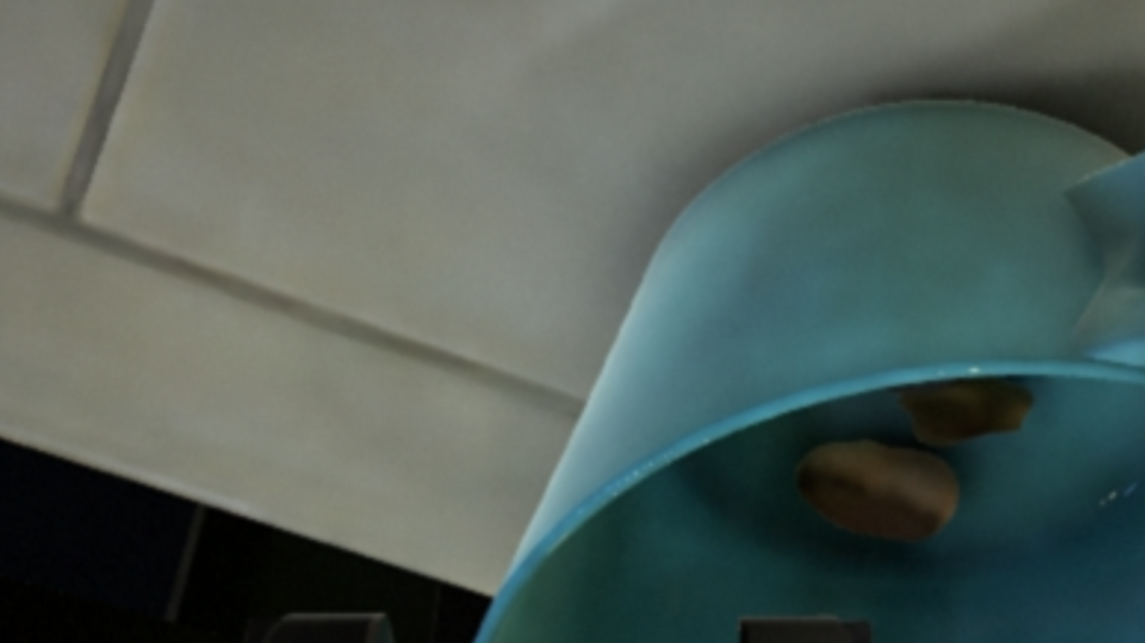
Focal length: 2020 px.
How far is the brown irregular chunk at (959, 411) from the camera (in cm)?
22.8
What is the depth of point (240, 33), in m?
0.214
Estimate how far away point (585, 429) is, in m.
0.190
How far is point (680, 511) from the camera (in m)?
0.243
